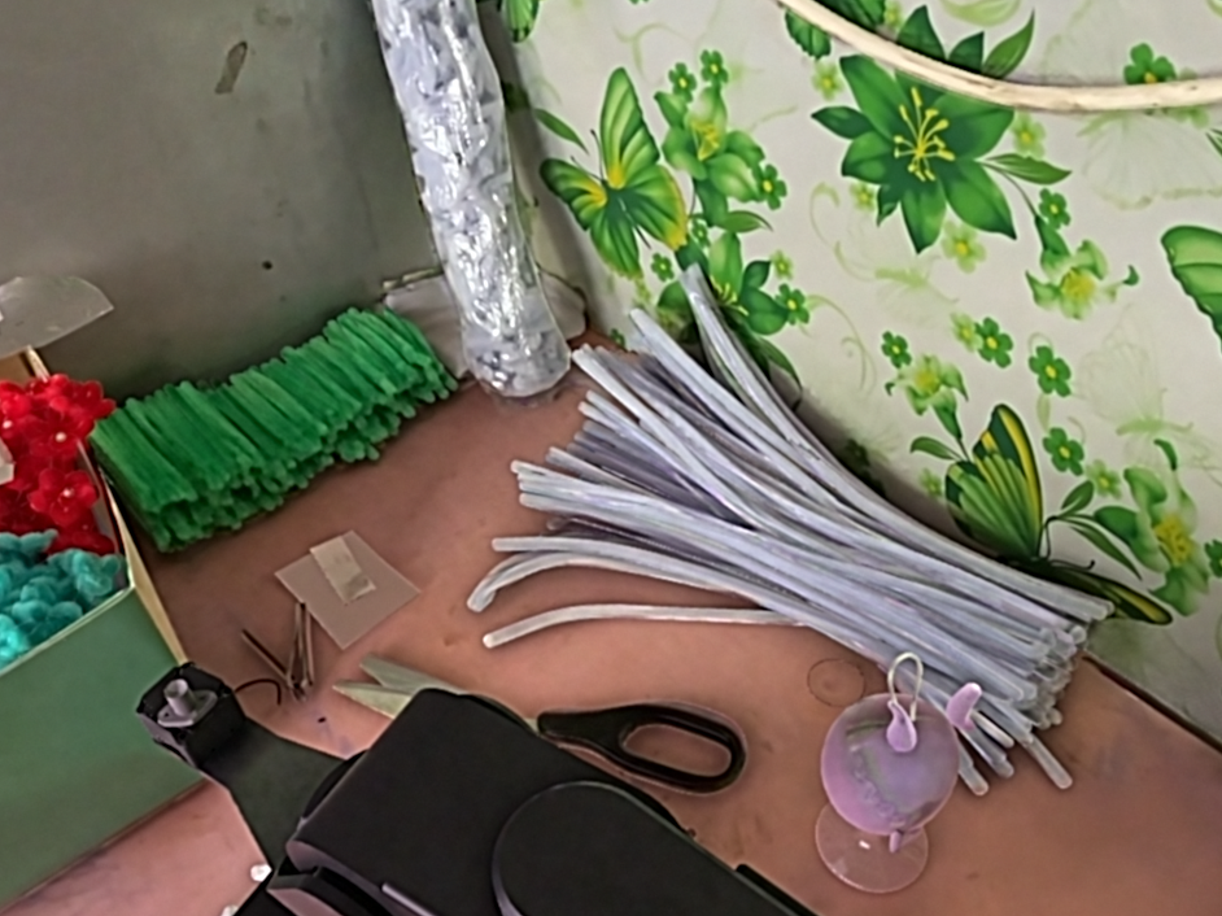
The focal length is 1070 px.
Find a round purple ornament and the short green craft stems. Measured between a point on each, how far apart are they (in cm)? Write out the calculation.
Round purple ornament: pixel (881, 790), depth ≈ 41.9 cm
Short green craft stems: pixel (183, 462), depth ≈ 65.2 cm
Offset in the image plane ≈ 38.7 cm
Depth offset = 65.2 - 41.9 = 23.3 cm
Straight-line distance = √(offset in the image plane² + depth offset²) = √(38.7² + 23.3²) = 45.2 cm
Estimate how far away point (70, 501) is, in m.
0.509
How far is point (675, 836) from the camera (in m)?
0.262
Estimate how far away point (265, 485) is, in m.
0.661
